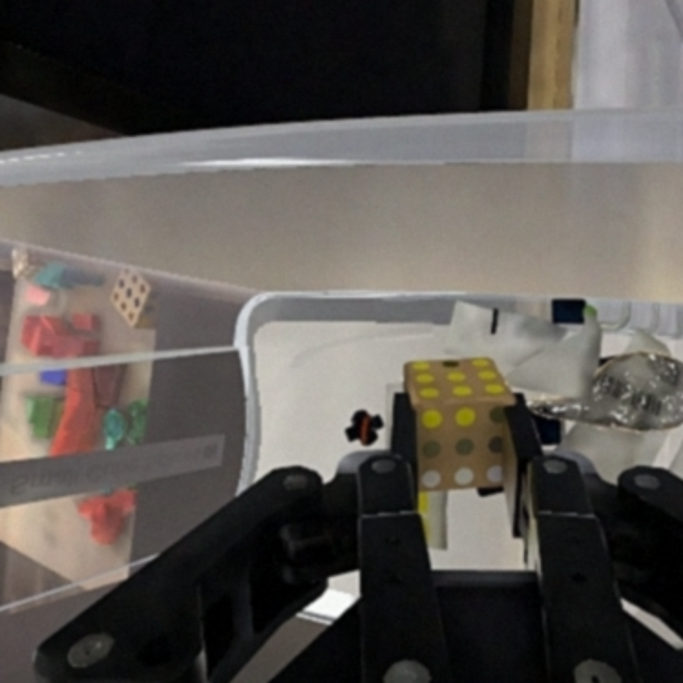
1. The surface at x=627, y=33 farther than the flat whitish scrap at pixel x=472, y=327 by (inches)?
6.5
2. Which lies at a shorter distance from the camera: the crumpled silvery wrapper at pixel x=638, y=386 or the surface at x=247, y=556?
surface at x=247, y=556
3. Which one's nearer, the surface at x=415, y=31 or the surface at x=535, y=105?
surface at x=415, y=31
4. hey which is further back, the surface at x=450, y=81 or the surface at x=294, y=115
surface at x=450, y=81
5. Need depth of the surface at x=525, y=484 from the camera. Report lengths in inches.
5.6
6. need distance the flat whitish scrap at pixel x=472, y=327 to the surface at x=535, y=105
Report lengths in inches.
7.5
